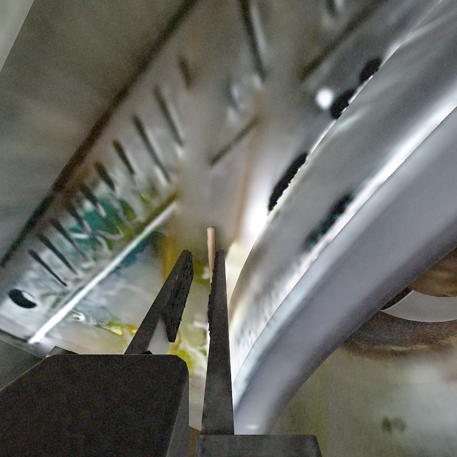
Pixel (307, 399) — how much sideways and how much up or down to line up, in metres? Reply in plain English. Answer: Roughly 0.150 metres right and 0.294 metres down.
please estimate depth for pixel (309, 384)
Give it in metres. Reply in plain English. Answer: The camera is 0.280 metres from pixel (309, 384).
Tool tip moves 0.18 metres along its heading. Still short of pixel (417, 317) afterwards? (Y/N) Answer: N.
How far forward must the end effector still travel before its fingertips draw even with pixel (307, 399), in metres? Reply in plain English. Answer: About 0.027 metres along the axis.
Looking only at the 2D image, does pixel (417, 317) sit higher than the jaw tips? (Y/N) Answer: N.
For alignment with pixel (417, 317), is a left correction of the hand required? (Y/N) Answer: N.
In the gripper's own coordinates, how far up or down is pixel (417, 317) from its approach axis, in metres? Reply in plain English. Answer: It's 0.159 metres down.
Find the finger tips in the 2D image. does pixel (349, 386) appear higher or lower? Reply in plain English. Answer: Pixel (349, 386) is lower in the 2D image.
